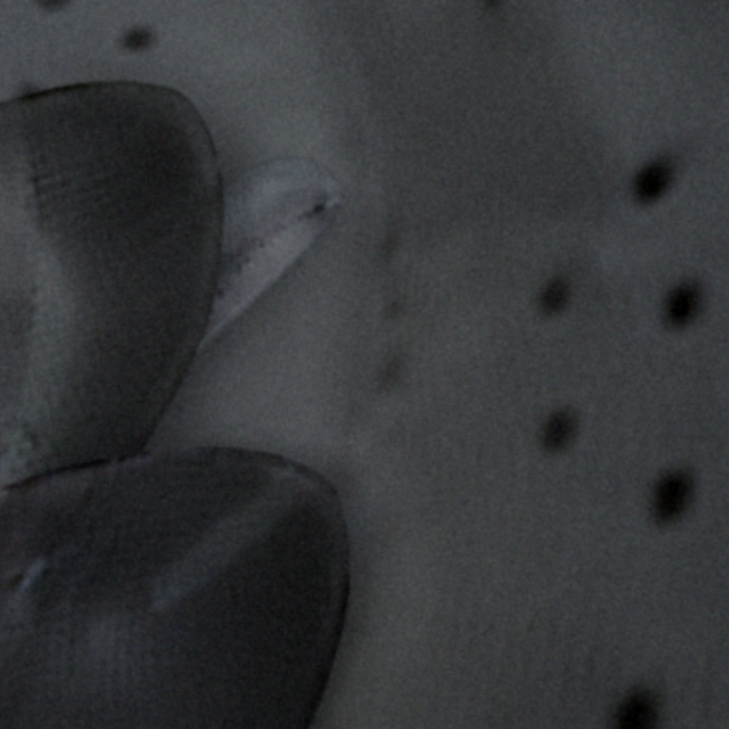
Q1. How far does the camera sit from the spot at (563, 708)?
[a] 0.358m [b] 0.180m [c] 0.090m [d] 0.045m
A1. [c]

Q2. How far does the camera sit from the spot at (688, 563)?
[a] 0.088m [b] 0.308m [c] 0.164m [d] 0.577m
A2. [a]

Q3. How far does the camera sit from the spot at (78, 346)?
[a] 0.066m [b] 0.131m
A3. [b]

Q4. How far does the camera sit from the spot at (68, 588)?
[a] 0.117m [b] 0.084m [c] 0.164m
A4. [a]

